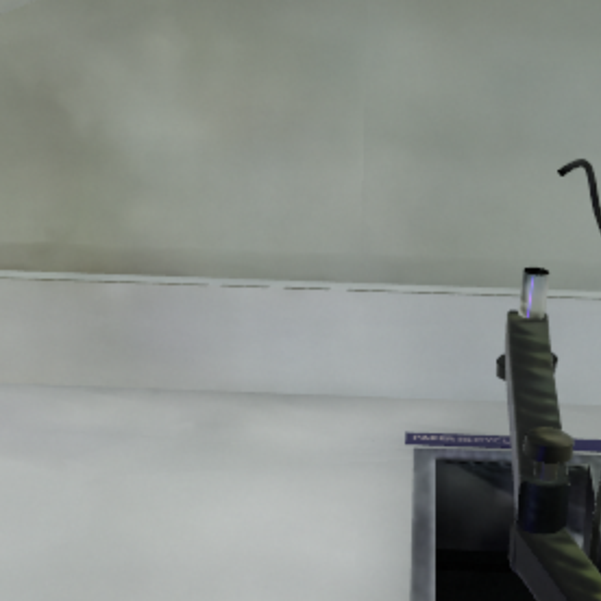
The estimated depth of pixel (86, 251) from the camera is 1.83 m.
The distance from the camera to pixel (410, 482) comes out to 1.66 m.
The 3D distance between pixel (236, 554) and pixel (410, 482) comes to 0.19 m.
From the lens, pixel (46, 438) is about 1.73 m away.
In camera coordinates, pixel (164, 101) has a depth of 1.78 m.
The depth of pixel (336, 120) is 1.77 m.
The estimated depth of pixel (236, 554) from the camera is 1.54 m.
